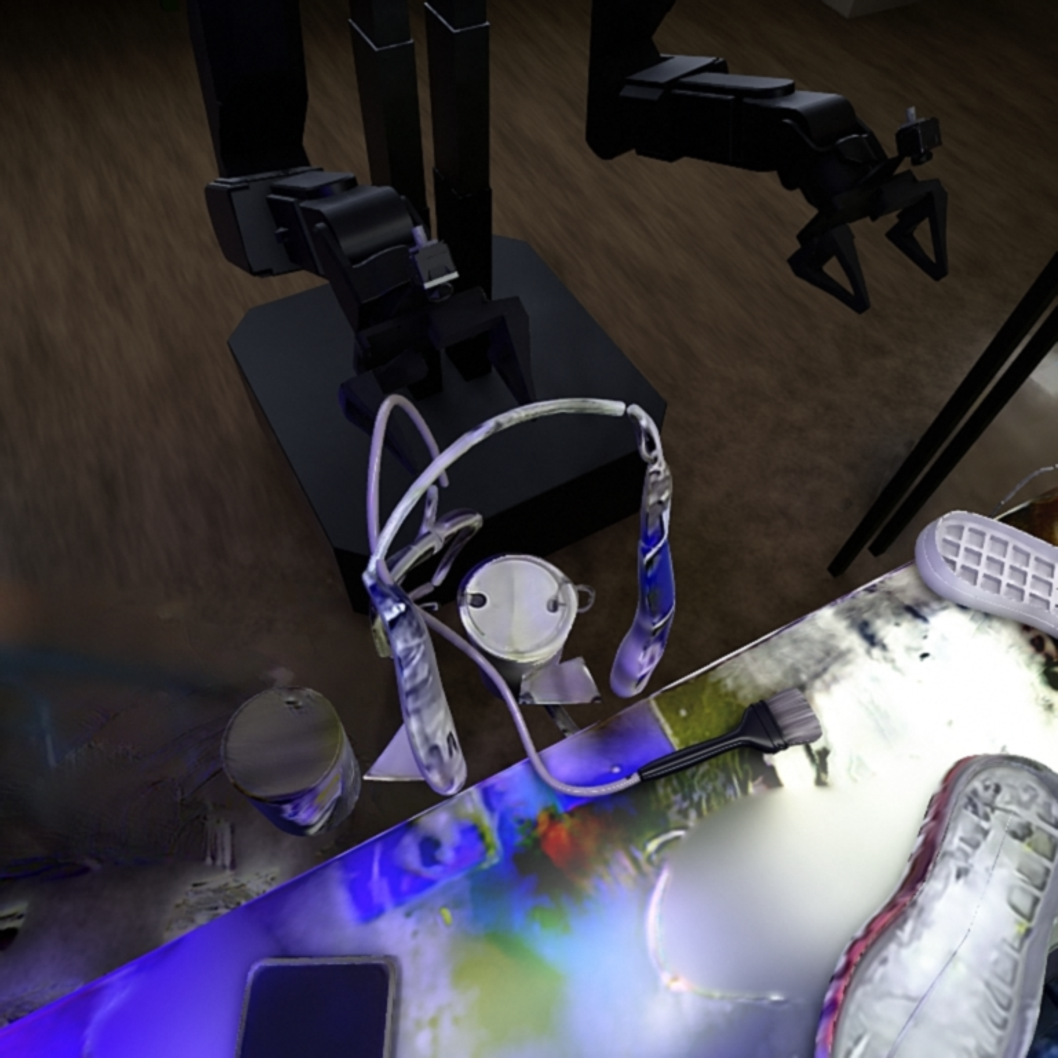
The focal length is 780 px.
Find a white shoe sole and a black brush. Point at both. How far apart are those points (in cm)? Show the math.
White shoe sole: pixel (998, 565), depth ≈ 58.7 cm
Black brush: pixel (796, 718), depth ≈ 51.4 cm
Offset in the image plane ≈ 20.1 cm
Depth offset = 58.7 - 51.4 = 7.3 cm
Total distance = sqrt(offset in the image plane^2 + depth offset^2) = sqrt(20.1^2 + 7.3^2) = 21.4 cm
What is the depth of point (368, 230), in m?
0.567
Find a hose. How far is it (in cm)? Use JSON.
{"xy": [542, 409], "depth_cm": 37.9}
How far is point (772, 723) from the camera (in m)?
0.512
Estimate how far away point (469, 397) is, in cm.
131.7
